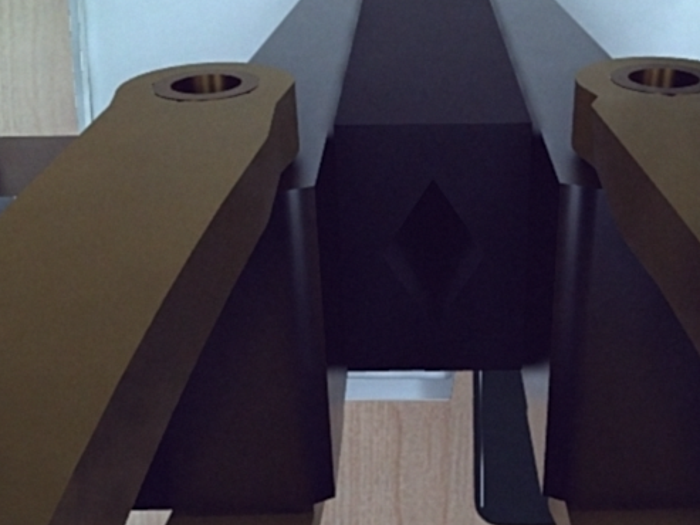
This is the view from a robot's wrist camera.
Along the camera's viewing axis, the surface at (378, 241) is 69 millimetres out.
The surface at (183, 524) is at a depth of 62 millimetres.
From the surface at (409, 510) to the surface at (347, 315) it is 229 millimetres.
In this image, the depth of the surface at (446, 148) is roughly 65 millimetres.
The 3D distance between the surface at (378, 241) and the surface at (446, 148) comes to 9 millimetres.
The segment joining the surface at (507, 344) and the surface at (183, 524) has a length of 27 millimetres.
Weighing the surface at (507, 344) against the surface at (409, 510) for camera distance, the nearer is the surface at (507, 344).
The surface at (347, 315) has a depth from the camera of 72 millimetres.
